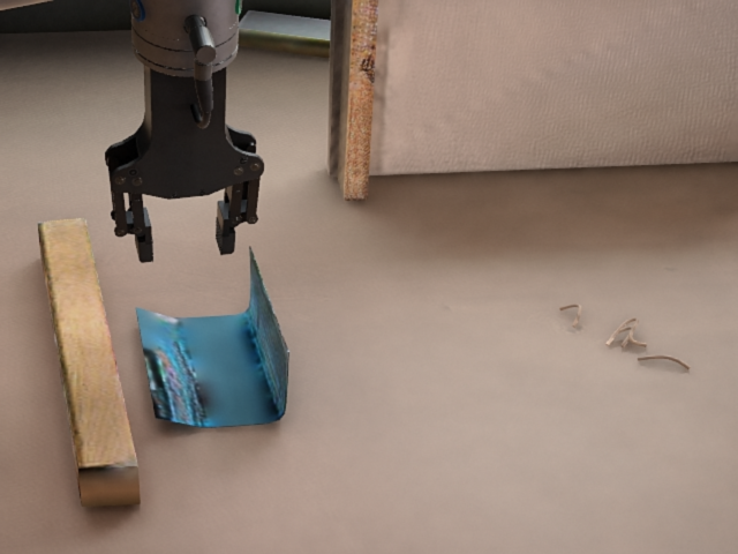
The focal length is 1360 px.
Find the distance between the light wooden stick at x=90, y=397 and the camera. 0.788 metres
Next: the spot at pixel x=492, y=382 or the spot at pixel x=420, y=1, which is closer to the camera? the spot at pixel x=492, y=382
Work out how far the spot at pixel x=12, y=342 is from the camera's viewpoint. 0.876 metres
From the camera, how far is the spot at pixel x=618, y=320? 0.930 metres
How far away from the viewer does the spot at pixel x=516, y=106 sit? 1.065 metres
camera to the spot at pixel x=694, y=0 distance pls 1.039 metres
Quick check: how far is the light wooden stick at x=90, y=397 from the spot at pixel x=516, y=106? 0.442 metres
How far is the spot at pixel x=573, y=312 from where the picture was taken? 0.936 metres
